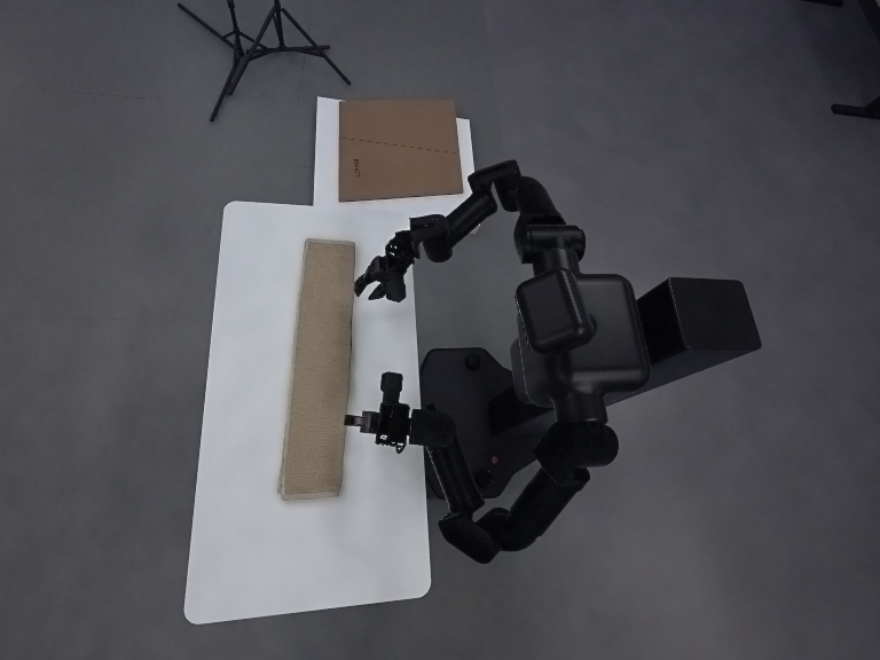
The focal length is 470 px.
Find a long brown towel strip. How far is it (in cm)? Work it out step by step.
Location: (334, 301)
Endpoints: (308, 499), (331, 239)
Apparent size = sqrt((331 - 308)**2 + (499 - 239)**2) = 261 px
Real size ~ 79.3 cm
Distance from the camera = focal length * real size / apparent size = 470 * 79.3 / 261 = 142.8 cm
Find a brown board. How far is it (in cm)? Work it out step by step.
Location: (390, 151)
Endpoints: (339, 151), (459, 149)
Apparent size = sqrt((459 - 339)**2 + (151 - 149)**2) = 120 px
Real size ~ 66.8 cm
Distance from the camera = focal length * real size / apparent size = 470 * 66.8 / 120 = 261.6 cm
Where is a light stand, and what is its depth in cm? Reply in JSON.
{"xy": [270, 16], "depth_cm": 246.6}
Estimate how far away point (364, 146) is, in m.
2.566
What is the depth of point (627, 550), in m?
2.199
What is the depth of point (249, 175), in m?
2.481
